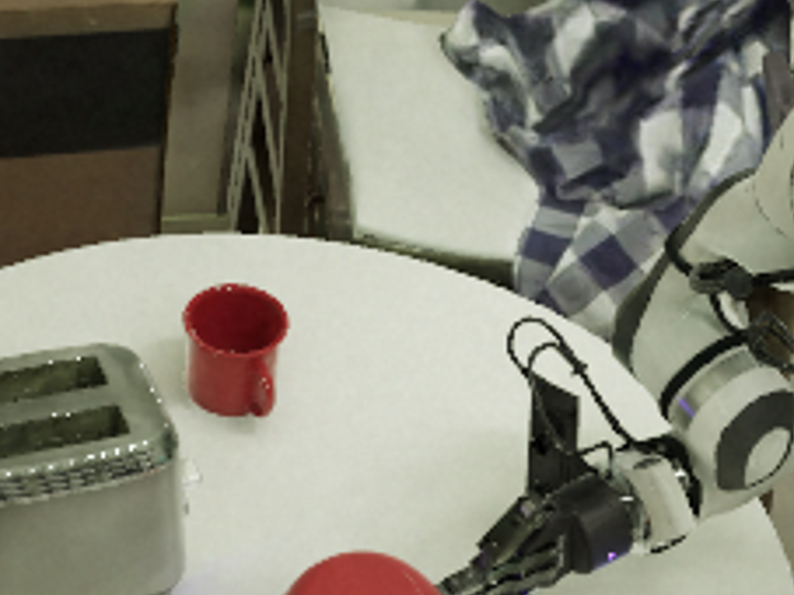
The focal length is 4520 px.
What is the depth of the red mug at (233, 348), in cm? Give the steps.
Actual size ≈ 11.6 cm
Opposite edges: (227, 416), (239, 283)
Size in the image = √((239 − 227)² + (416 − 283)²) = 134 px
Depth = focal length × actual size ÷ size in the image = 4520 × 11.6 ÷ 134 = 391.3 cm
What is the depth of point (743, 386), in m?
3.695
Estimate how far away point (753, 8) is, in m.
4.616
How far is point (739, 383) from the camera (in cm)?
369.7
